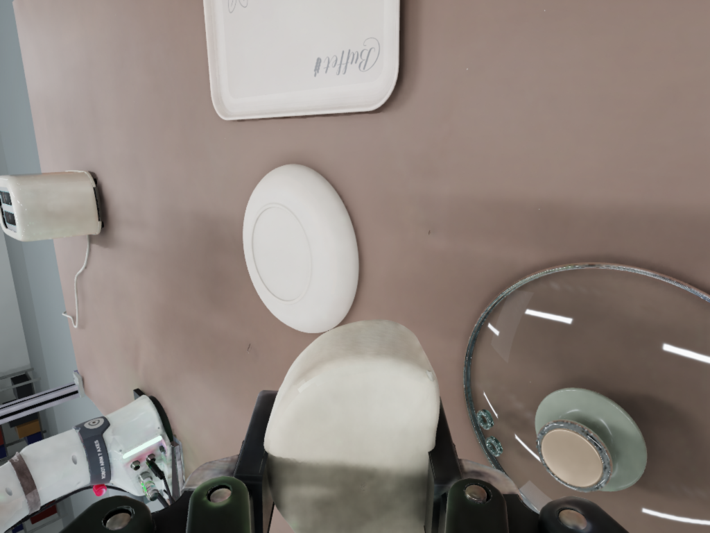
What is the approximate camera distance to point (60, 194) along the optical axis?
0.955 meters

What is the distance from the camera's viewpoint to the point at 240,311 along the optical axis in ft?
2.239

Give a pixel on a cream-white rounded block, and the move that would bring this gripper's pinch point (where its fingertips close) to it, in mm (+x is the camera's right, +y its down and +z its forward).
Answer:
(356, 376), offset (1, -23, -37)

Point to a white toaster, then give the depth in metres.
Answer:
(40, 196), 0.932 metres

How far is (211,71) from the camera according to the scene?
0.593 metres

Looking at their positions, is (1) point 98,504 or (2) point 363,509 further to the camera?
(2) point 363,509

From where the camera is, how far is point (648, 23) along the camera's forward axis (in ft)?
0.906

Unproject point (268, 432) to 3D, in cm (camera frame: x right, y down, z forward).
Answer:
(-2.1, 4.0, 11.4)

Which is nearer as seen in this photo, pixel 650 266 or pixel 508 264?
pixel 650 266

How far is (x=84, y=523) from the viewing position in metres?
0.090

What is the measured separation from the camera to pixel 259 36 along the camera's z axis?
1.728ft

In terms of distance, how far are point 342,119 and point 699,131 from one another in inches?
11.55

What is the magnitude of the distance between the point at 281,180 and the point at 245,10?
20.2 cm

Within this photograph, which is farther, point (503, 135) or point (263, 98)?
point (263, 98)

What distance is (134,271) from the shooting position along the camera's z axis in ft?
3.141

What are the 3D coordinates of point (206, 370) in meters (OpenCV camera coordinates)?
(-0.252, 0.177, 0.804)

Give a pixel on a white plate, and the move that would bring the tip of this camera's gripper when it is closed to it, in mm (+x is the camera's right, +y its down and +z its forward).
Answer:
(279, 249), offset (-84, -67, 387)

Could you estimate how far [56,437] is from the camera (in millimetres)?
896

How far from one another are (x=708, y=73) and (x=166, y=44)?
66.8cm

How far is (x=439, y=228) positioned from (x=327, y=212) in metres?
0.125
